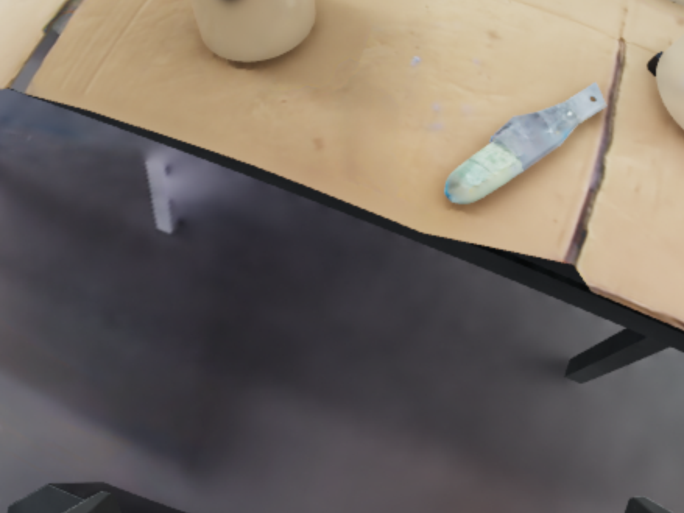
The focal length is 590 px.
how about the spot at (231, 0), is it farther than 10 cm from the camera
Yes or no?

Yes.

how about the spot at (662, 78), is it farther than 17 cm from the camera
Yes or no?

Yes.

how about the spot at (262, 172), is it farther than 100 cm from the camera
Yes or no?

No.

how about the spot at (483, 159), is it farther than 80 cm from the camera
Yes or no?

No.

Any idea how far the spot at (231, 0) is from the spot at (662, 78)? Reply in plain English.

It's about 28.8 cm.

